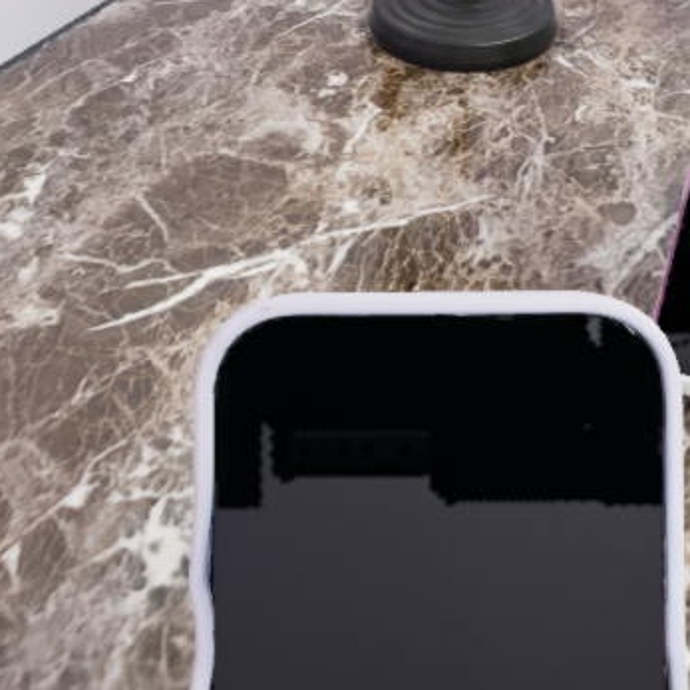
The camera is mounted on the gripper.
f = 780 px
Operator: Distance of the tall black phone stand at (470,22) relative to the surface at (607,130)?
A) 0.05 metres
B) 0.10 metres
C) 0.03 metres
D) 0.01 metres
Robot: B
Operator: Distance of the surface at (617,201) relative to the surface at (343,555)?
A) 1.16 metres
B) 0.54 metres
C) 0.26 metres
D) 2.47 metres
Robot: C
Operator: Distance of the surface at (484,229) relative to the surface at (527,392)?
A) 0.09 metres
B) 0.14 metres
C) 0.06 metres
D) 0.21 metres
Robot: D
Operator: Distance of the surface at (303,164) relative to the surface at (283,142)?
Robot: 0.02 metres
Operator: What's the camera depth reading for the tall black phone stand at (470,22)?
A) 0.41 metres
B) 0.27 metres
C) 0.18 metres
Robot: A
